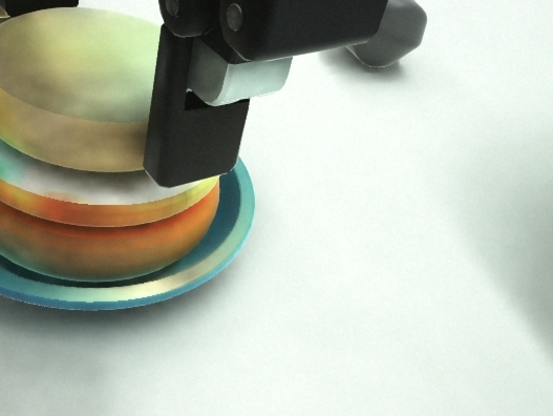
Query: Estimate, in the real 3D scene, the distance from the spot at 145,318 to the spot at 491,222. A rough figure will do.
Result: 13 centimetres
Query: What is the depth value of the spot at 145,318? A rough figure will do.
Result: 19 centimetres
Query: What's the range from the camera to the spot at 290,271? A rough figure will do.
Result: 22 centimetres
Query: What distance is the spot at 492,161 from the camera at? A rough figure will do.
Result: 29 centimetres
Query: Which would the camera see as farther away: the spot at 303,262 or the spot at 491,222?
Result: the spot at 491,222
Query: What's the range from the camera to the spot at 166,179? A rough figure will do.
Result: 16 centimetres
